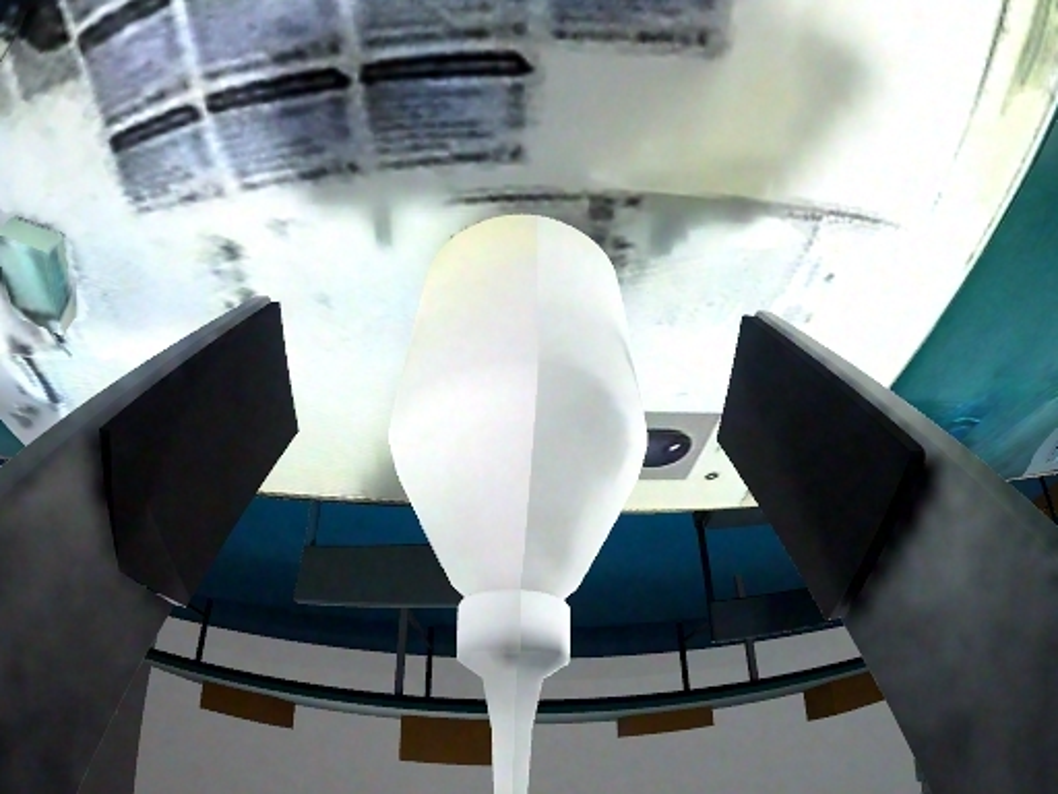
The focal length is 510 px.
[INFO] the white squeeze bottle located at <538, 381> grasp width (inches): 2.5
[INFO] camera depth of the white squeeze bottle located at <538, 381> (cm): 11.6
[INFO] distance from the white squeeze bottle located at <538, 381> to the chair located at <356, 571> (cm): 66.8
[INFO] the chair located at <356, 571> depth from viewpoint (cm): 67.9
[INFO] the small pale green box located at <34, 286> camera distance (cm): 15.5
